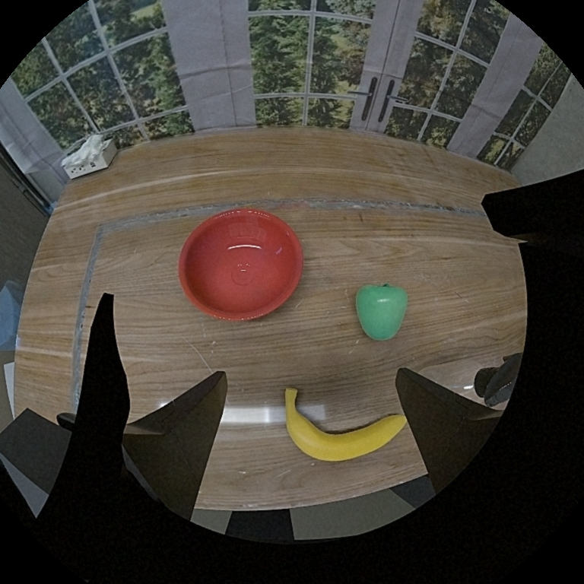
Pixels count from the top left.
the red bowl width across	161 mm.
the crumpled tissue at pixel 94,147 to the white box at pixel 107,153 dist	42 mm.
